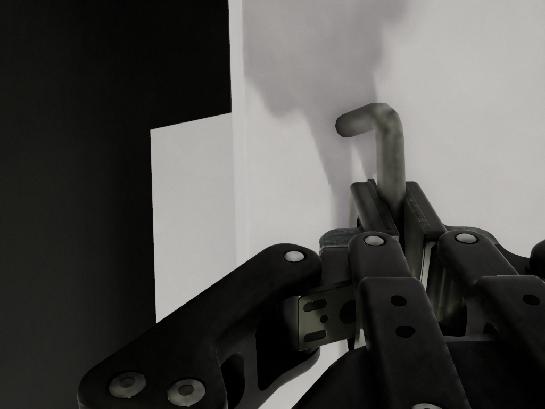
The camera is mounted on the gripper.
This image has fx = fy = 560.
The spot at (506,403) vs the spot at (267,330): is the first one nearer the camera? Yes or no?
yes
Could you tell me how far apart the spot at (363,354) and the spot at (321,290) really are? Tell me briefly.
Looks like 0.027 m.
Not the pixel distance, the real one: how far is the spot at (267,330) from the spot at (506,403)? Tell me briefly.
Close to 0.061 m.
